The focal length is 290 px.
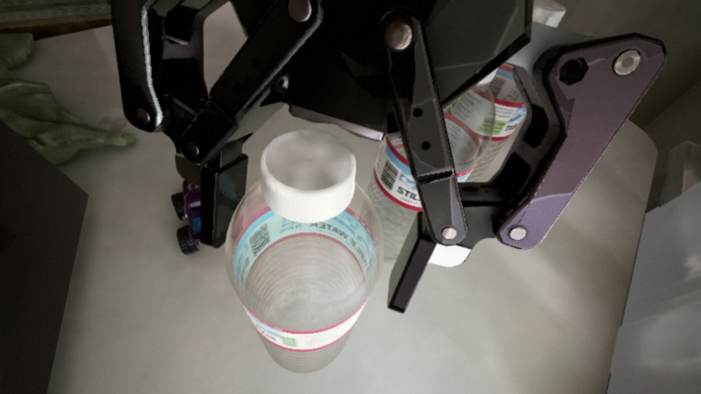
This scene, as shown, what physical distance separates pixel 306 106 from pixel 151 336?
231mm

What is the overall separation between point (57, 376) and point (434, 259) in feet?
0.880

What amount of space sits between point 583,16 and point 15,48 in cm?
121.9

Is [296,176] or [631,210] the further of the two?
[631,210]

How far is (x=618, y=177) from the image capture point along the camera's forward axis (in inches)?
15.98

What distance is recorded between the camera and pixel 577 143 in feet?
0.235

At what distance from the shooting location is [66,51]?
42.0cm

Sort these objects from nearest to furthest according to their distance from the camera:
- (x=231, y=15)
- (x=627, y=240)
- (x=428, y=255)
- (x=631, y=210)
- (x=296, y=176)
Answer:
(x=296, y=176) < (x=428, y=255) < (x=627, y=240) < (x=631, y=210) < (x=231, y=15)

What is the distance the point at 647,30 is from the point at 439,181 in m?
1.076

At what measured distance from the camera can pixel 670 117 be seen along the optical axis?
28.87 inches

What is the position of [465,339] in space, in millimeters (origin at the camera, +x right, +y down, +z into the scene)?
(98, 122, 244)

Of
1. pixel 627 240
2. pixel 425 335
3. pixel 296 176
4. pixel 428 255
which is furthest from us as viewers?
pixel 627 240

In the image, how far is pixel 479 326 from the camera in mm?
253

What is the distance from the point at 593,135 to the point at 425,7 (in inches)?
2.03

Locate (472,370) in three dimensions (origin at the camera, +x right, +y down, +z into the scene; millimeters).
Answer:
(98, 140, 230)

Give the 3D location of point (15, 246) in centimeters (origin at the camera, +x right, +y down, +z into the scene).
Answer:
(-19.7, 2.9, 16.8)

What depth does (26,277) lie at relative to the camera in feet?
0.562

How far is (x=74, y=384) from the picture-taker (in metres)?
0.194

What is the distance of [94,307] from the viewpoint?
223 millimetres

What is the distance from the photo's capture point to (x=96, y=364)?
202mm

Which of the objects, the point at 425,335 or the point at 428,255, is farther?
the point at 425,335

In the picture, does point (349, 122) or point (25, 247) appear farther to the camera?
point (25, 247)

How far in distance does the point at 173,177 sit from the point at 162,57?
25.5 cm
